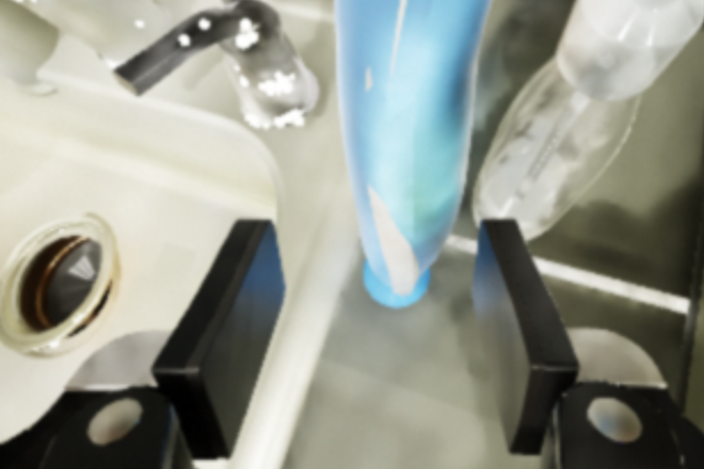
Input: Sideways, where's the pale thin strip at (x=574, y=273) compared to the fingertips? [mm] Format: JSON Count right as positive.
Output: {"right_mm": 84}
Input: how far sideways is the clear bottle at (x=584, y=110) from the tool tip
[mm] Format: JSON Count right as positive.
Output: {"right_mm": 46}
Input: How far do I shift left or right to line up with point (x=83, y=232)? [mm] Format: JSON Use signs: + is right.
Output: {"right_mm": -277}
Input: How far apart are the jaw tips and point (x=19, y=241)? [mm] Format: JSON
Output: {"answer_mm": 436}
